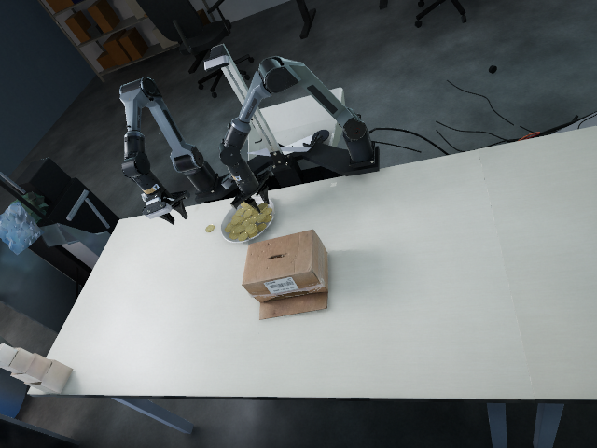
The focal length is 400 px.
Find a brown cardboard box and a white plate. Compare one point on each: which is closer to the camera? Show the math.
Brown cardboard box: pixel (289, 260), depth ≈ 101.5 cm
White plate: pixel (229, 213), depth ≈ 138.5 cm
Comparison: 101.5 < 138.5
Answer: brown cardboard box
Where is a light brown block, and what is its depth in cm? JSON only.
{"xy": [62, 371], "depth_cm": 117.3}
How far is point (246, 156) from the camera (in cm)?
301.9
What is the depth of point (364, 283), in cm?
101.5
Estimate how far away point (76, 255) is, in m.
2.347
